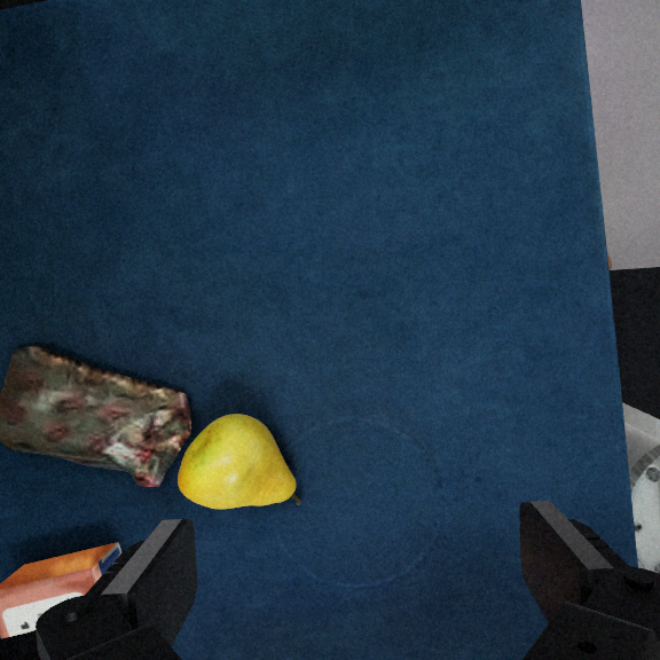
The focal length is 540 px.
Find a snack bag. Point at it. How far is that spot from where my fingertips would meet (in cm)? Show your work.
Where the fingertips would meet: at (358, 535), depth ~ 14.7 cm
Snack bag: at (143, 426), depth ~ 44.4 cm
Forward = object depth - fingertip depth = 44.4 - 14.7 = 29.7 cm
Right of the fingertips ~ -17.9 cm
Down from the fingertips ~ 2.4 cm
Straight-line distance = sqrt(forward**2 + right**2 + down**2) = sqrt(29.7**2 + (-17.9)**2 + 2.4**2) = 34.8 cm
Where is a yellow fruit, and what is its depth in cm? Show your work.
Position in the image: (258, 472)
Edges: (181, 465), (283, 457)
Size in pixels = sqrt((283 - 181)**2 + (465 - 457)**2) = 102 px
Physical size ~ 7.9 cm
Distance = focal length * physical size / size in pixels = 540 * 7.9 / 102 = 41.8 cm
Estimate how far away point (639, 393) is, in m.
0.53
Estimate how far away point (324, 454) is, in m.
0.47
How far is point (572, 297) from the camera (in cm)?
45.6
